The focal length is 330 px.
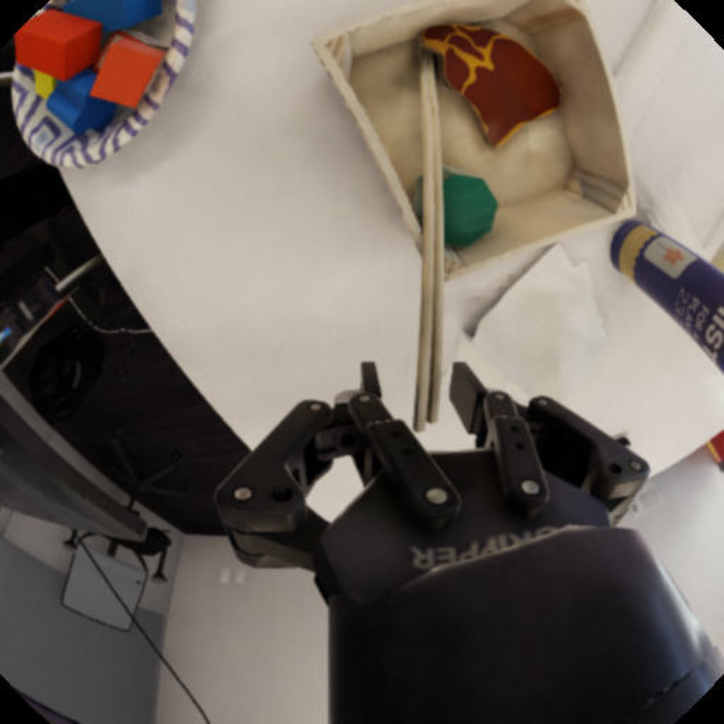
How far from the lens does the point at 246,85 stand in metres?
0.137

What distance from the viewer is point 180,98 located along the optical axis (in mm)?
135

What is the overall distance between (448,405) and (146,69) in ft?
1.138

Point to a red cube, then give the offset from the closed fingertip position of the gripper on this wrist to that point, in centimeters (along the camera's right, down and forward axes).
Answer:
[123,78], offset (-14.4, -14.6, -8.5)

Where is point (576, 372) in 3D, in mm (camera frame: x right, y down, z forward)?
(172, 9, 226)

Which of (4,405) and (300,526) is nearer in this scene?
(300,526)

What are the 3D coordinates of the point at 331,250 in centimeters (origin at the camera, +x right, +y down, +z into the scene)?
(-2.0, -7.5, 21.2)

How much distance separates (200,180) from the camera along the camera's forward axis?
17.4 centimetres

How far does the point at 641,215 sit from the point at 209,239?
1.101 ft

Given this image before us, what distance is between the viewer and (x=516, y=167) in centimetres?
16.8

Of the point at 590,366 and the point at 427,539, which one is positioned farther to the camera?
the point at 590,366

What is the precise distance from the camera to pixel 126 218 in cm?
18.3

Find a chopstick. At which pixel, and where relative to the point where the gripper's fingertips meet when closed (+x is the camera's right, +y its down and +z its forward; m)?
(436,320), offset (0.008, -0.028, -0.017)

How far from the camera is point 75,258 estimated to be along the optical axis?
890 mm

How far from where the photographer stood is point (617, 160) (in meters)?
0.115

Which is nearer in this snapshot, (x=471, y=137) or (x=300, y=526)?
(x=300, y=526)

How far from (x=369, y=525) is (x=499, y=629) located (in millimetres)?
47

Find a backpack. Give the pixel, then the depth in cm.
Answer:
(58, 378), 85.5 cm

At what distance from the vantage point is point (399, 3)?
0.105m

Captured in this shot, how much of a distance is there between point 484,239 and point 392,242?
0.214 ft
